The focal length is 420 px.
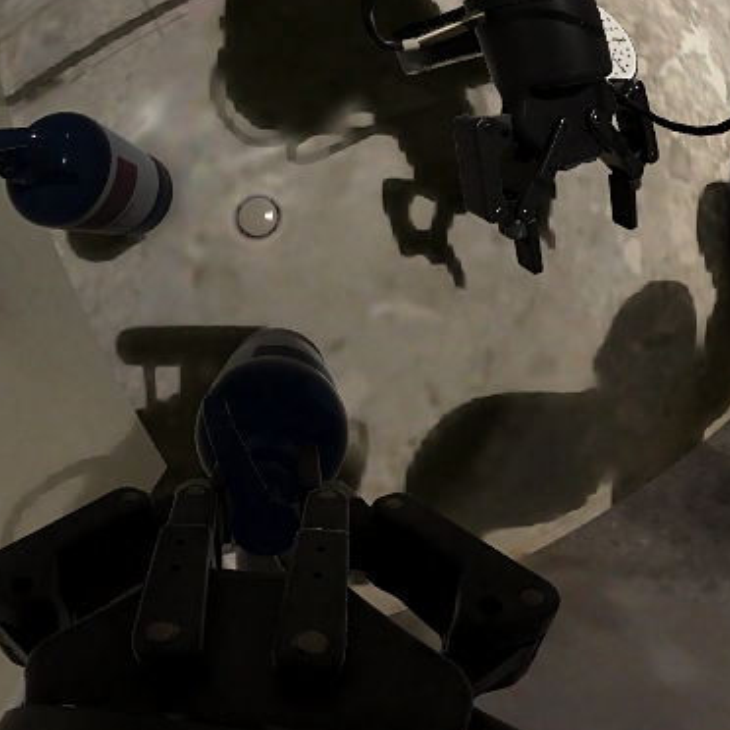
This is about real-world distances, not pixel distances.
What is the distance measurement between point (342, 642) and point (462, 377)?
321 mm

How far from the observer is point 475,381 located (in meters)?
0.370

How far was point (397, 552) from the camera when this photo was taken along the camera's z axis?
110mm

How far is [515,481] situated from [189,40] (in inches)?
20.33

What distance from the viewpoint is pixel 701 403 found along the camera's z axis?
418mm

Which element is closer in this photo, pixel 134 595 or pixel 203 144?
pixel 134 595

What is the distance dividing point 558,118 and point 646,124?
0.272 ft

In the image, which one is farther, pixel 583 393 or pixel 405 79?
pixel 583 393

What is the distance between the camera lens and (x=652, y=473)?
430 mm

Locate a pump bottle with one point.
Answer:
[93, 189]

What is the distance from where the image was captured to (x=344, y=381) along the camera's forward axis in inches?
14.00

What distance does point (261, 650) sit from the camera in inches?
2.47

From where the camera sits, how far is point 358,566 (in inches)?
4.41

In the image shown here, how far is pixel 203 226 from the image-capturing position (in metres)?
0.312

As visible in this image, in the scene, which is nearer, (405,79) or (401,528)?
(401,528)

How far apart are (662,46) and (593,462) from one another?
0.493m

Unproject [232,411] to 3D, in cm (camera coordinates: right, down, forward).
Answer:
(-5.3, 1.9, 16.2)

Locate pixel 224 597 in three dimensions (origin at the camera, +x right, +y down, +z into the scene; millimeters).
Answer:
(-28, 48, 75)
